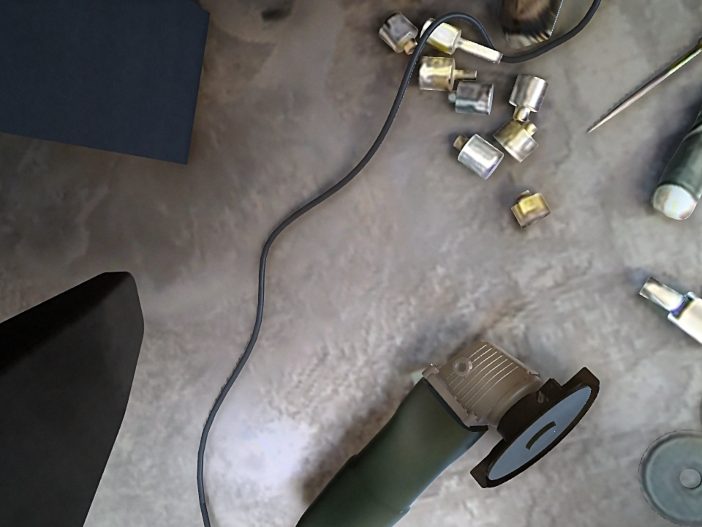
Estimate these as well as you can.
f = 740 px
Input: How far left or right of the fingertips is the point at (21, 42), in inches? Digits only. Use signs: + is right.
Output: -9
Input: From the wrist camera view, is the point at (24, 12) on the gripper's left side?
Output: yes
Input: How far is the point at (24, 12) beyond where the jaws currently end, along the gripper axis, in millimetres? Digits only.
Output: 384
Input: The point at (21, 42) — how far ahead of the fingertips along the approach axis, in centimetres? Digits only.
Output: 38
